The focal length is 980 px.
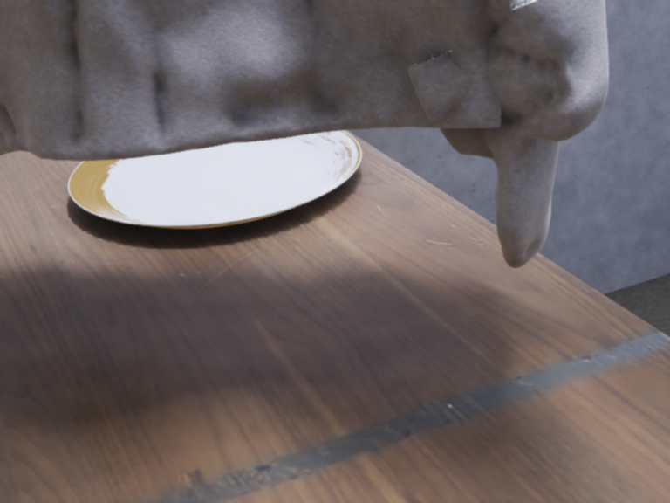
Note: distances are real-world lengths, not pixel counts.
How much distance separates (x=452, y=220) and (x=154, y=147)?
14.14 inches

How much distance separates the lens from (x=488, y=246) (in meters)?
0.739

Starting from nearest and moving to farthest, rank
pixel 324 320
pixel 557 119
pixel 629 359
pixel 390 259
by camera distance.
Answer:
pixel 557 119
pixel 629 359
pixel 324 320
pixel 390 259

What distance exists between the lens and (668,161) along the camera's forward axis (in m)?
2.299

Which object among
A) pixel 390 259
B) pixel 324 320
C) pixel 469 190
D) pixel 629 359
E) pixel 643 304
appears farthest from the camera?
pixel 643 304

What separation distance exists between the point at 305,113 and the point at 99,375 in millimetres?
234

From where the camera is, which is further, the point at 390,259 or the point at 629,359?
the point at 390,259

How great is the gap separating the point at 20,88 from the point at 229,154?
18.21 inches

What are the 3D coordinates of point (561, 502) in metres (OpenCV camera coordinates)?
(0.112, 0.124, 0.486)

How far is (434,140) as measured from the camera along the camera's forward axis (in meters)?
2.007

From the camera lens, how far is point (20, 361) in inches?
25.27

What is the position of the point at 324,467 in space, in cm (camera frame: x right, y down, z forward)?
(-0.5, 11.5, 52.3)

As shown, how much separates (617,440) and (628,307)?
187.4 centimetres

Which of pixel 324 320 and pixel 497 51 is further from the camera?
pixel 324 320

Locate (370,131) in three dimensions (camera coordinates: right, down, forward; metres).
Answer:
(0.070, -0.237, 1.938)

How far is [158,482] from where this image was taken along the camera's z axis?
523 millimetres

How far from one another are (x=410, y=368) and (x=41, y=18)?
295 millimetres

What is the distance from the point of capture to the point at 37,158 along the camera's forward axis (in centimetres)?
98.7

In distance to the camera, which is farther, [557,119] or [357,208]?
[357,208]

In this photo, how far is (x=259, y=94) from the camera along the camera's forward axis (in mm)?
487

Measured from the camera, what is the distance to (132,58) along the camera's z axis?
1.502 ft

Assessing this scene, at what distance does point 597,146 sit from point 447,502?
1.816 m

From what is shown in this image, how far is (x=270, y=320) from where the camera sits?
66.6 cm
